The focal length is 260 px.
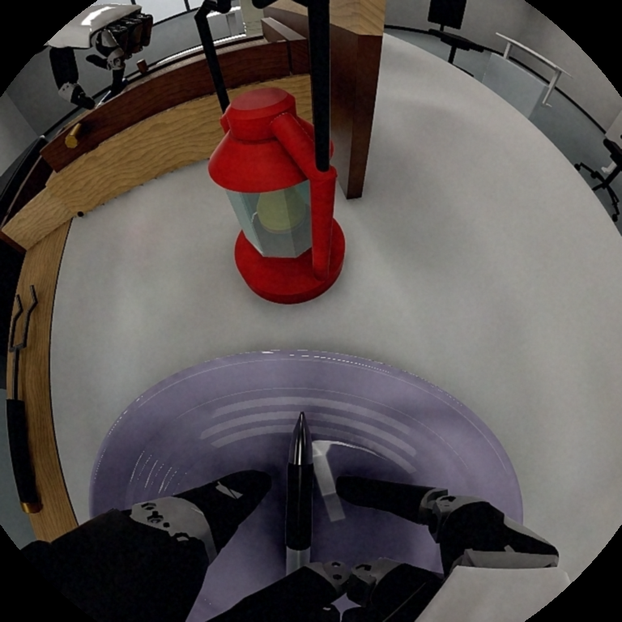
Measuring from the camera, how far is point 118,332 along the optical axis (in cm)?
12.7

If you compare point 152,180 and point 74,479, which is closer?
point 74,479

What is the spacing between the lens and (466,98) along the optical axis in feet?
0.707

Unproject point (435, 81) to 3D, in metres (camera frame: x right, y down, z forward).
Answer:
(0.174, -0.320, 0.232)

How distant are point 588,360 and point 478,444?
136 mm

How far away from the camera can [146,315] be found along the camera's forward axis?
130mm

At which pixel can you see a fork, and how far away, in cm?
[18,297], 13.2 cm

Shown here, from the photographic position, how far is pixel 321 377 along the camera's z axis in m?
0.092

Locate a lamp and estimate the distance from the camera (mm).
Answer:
(296, 222), 86 mm

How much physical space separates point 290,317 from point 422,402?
7.2 cm

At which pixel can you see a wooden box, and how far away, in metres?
(172, 89), 0.111 metres

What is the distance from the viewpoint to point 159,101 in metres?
0.115

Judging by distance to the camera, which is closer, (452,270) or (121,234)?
(452,270)

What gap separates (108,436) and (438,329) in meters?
0.162

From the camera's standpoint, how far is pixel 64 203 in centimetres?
14.4

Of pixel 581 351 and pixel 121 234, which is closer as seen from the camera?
pixel 581 351

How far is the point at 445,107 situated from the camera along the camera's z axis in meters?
0.200

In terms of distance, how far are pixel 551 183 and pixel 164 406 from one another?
35.8 centimetres

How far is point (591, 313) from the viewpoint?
0.380ft

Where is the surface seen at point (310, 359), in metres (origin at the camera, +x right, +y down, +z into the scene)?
(0.000, 0.016, 0.086)
